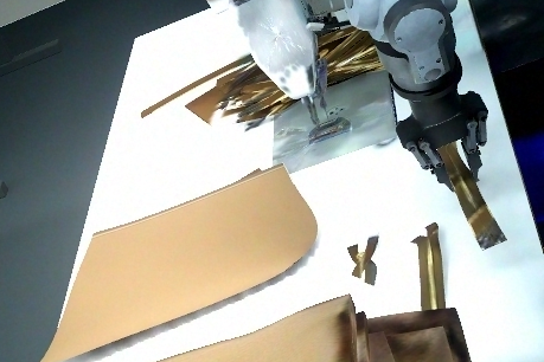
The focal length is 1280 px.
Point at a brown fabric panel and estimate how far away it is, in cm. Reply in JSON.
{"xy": [272, 226], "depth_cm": 156.6}
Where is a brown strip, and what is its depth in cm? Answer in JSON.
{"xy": [490, 230], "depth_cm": 130.1}
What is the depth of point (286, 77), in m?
1.654
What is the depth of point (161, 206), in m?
1.781
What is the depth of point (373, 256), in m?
1.446
